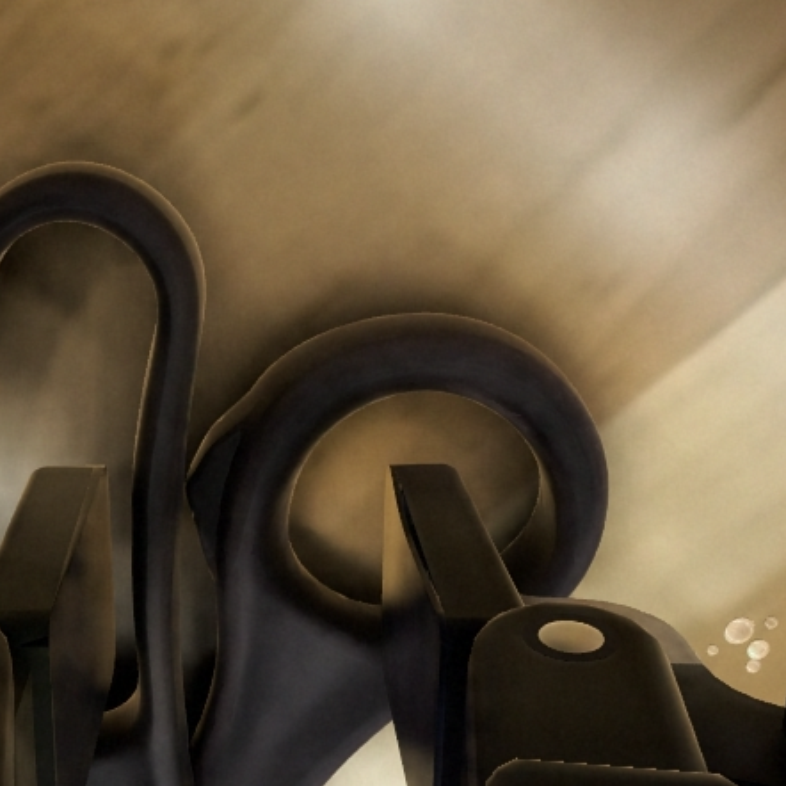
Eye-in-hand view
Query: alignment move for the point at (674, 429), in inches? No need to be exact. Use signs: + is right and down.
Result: 2, 0
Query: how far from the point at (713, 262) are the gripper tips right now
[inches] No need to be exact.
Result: 2
